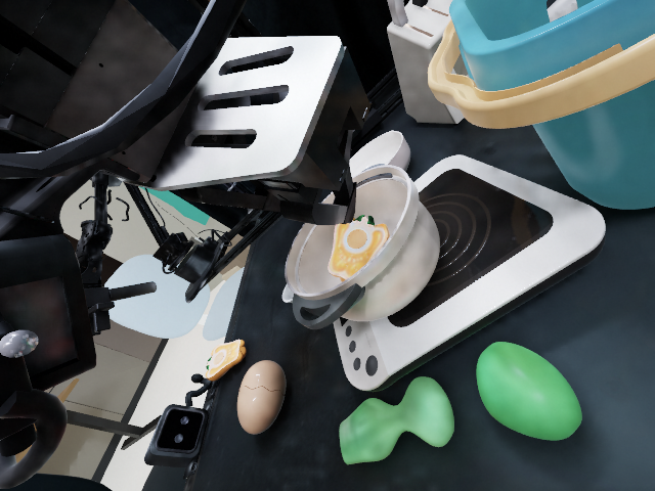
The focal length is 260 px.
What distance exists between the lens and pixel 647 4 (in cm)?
6.4

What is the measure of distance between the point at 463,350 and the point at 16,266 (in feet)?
0.666

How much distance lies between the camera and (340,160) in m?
0.082

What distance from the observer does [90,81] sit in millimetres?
73

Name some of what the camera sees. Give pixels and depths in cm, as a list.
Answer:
- brown egg [265, 409]: 22.1 cm
- green rounded toy [527, 380]: 10.9 cm

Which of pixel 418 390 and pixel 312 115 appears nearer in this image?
pixel 312 115

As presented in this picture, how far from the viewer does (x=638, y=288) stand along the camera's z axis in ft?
0.416

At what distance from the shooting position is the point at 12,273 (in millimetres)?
63

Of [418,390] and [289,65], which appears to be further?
[418,390]

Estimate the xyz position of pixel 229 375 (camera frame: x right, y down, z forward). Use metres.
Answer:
(-0.131, 0.175, 0.345)

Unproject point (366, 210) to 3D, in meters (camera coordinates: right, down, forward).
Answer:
(0.037, -0.033, 0.239)

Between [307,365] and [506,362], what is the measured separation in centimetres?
18.2

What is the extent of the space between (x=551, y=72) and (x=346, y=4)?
66.3 centimetres

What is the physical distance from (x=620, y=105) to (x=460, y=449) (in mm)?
170

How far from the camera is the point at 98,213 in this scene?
591 mm

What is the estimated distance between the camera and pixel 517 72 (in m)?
0.092

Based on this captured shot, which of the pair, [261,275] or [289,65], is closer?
[289,65]

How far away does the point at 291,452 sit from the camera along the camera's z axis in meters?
0.209
